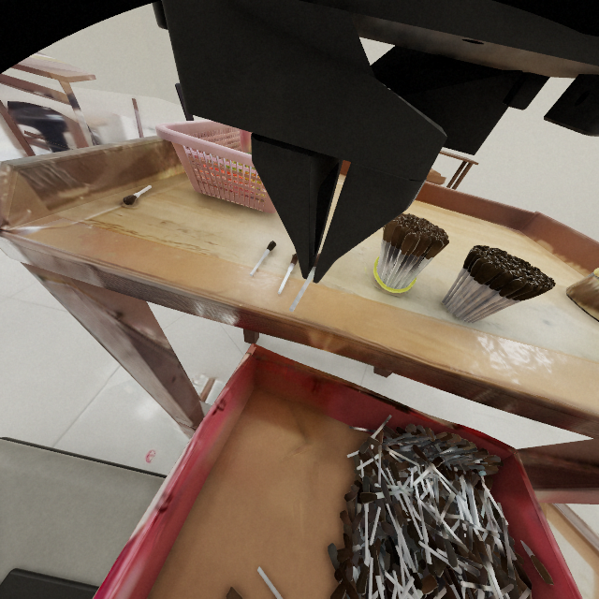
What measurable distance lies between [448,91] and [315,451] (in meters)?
0.30

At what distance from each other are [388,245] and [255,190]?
0.573 feet

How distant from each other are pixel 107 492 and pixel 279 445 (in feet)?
1.48

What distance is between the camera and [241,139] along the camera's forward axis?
381 mm

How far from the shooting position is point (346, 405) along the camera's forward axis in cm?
26.2

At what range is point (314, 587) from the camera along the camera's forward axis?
0.550 ft

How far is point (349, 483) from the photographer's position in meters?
0.22

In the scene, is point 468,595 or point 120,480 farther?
point 120,480

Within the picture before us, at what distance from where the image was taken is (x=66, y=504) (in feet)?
1.24

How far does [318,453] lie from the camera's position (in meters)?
0.23

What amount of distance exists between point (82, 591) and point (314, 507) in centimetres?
45.5

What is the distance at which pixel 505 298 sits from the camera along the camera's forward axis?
0.16 meters

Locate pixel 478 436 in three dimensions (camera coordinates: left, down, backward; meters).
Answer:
(-0.219, 0.167, -0.245)

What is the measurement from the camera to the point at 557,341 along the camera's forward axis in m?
0.20

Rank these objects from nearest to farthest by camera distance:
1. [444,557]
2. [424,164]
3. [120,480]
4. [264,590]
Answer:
[424,164] < [264,590] < [444,557] < [120,480]

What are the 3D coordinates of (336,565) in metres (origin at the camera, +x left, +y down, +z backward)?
(-0.032, 0.231, -0.174)

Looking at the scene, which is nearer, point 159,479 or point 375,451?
point 375,451
